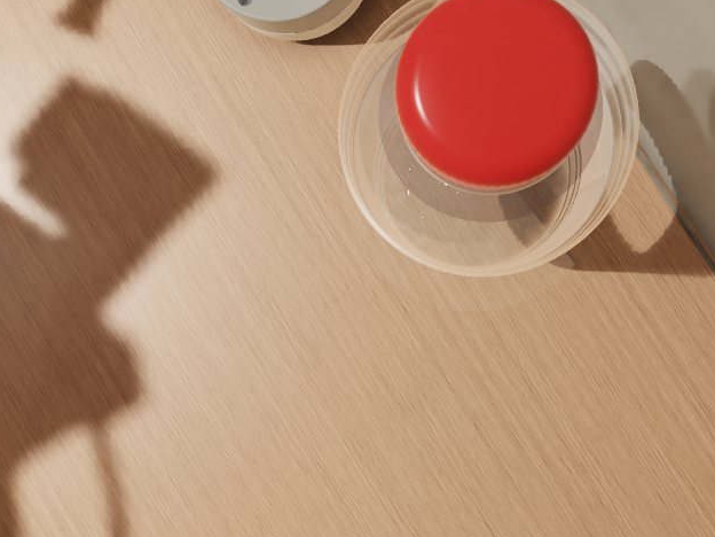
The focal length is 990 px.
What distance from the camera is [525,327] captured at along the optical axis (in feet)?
1.17

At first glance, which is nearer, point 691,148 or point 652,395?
point 691,148

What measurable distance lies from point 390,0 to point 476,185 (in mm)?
221

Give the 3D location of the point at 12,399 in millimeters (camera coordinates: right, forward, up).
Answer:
(-132, 375, -50)

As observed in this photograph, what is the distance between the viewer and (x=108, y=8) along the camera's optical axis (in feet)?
1.21

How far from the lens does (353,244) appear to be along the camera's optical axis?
14.25 inches

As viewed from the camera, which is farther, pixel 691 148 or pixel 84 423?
pixel 84 423

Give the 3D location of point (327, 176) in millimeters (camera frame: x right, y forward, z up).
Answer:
(-11, 362, 34)

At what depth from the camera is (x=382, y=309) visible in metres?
0.36

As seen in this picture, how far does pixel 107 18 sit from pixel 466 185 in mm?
251

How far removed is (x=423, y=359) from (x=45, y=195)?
155mm

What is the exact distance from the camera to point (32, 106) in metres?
0.37

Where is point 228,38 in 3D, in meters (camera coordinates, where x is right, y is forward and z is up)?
(-0.048, 0.365, 0.085)

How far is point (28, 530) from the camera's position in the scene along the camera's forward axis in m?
0.38

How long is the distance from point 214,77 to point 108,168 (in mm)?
53

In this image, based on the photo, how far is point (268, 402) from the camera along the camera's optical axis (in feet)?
1.20

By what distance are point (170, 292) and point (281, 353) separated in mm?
48

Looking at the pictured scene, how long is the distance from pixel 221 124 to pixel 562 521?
190 mm

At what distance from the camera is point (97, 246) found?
1.217 feet

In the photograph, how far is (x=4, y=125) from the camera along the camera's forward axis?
14.72 inches
